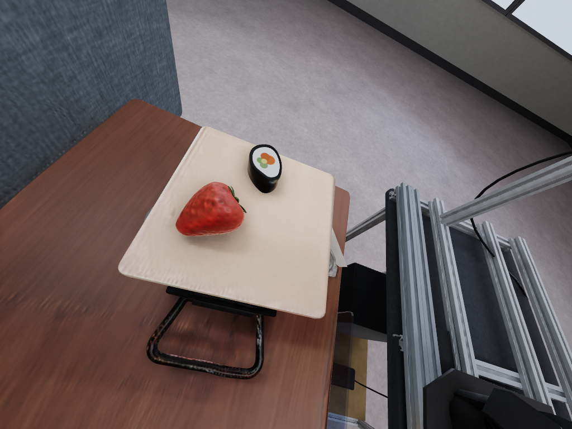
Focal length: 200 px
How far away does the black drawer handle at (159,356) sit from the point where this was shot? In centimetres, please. 17.1
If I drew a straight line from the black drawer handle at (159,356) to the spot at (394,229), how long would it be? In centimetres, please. 40.9
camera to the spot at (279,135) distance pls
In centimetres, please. 139.8
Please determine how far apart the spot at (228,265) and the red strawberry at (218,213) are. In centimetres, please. 4.7
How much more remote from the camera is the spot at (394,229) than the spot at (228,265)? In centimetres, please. 24.7
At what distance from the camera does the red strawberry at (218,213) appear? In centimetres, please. 13.0
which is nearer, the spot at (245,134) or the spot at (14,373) spot at (14,373)
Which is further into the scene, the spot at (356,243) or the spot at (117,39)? spot at (356,243)
